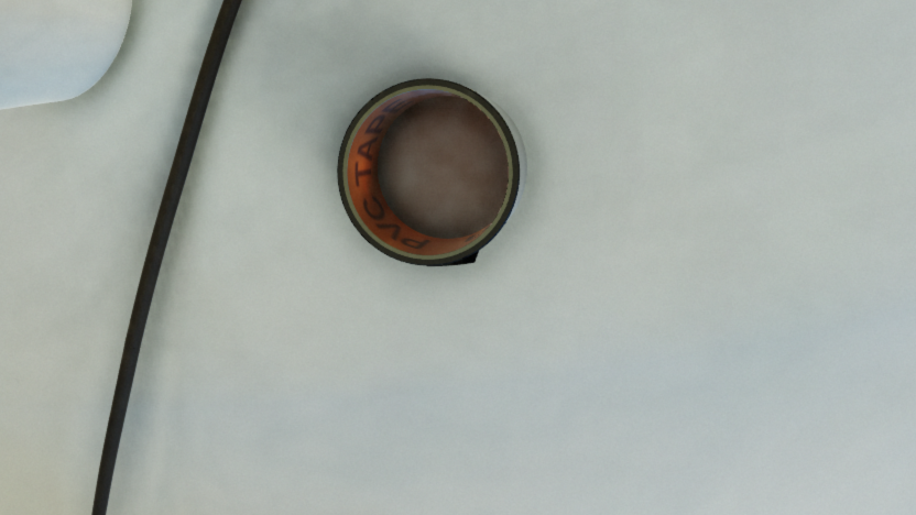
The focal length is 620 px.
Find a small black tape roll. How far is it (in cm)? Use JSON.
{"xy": [367, 194], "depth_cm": 16.9}
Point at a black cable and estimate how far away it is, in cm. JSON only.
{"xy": [163, 230], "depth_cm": 18.0}
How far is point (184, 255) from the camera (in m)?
0.191
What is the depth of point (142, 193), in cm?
18.7
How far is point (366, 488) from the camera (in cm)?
20.5
